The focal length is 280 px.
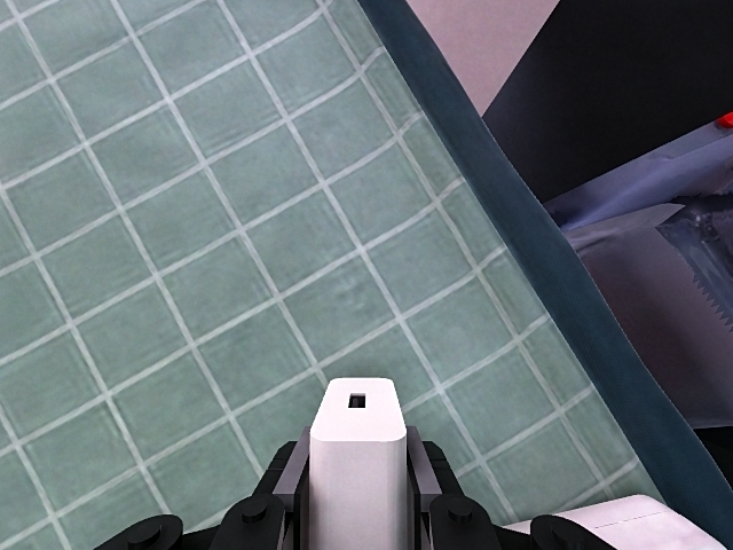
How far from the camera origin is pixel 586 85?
241mm

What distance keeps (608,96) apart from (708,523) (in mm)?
285

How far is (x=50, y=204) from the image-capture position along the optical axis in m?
0.142

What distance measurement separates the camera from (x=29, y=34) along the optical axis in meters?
0.147

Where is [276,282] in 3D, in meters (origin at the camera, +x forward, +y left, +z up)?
(0.140, 0.045, -0.004)

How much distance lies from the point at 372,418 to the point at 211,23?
20.2 centimetres

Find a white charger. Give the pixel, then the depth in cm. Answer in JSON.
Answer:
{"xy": [367, 448], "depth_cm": 6.9}

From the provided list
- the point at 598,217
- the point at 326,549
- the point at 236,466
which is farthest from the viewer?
the point at 598,217

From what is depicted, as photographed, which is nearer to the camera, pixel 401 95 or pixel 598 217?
pixel 401 95

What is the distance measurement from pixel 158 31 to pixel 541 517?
0.800 feet

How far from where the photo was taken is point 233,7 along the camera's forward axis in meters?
0.147

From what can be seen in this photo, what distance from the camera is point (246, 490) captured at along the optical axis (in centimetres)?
13.5

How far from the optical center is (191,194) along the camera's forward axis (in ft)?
0.467

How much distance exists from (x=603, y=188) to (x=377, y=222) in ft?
1.661

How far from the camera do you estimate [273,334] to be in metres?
0.139

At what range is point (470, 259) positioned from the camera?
141 mm

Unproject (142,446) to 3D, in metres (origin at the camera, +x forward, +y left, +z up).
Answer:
(0.136, 0.108, -0.083)
